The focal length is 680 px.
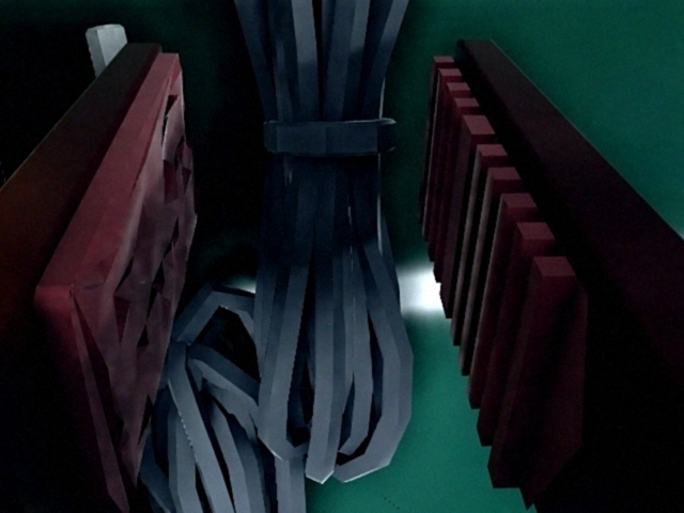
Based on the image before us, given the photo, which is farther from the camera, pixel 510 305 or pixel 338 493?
pixel 338 493

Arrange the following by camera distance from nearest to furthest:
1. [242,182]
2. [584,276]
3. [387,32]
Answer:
1. [584,276]
2. [387,32]
3. [242,182]

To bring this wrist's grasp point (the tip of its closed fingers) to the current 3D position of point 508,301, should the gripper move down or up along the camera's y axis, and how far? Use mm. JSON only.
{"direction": "down", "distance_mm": 17}

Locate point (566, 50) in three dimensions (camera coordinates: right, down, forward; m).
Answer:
(0.031, -0.028, 0.094)

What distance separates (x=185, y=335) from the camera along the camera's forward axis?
0.305 feet

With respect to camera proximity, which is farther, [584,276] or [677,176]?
[677,176]

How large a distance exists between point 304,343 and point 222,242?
0.073 feet

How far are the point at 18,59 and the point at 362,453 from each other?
7.5cm

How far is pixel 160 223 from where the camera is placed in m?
0.061

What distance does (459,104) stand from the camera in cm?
6.3

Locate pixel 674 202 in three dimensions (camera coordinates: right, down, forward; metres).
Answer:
(0.047, -0.008, 0.099)

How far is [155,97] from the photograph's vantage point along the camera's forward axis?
0.061 m

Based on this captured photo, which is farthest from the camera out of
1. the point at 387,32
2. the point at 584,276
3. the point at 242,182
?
the point at 242,182

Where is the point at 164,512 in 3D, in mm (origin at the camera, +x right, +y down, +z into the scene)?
(-26, 37, 98)

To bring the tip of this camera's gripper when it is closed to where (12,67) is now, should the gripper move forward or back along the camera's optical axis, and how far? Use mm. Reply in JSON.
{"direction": "forward", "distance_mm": 17}

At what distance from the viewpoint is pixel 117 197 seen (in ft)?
0.155

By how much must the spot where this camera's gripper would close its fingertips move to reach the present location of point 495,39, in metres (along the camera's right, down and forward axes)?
(0.025, -0.016, 0.014)

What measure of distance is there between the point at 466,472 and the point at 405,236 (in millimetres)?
40

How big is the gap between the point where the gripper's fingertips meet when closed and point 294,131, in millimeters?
2

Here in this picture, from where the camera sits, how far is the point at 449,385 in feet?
0.350

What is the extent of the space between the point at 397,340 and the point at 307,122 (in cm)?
3.0

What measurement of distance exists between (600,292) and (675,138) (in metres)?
0.067

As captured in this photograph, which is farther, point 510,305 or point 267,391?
point 267,391

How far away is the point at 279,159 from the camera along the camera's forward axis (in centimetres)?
8.6

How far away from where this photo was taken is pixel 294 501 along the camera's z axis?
0.095 meters

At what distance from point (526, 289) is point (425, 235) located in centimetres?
3.6

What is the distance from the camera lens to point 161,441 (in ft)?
0.315
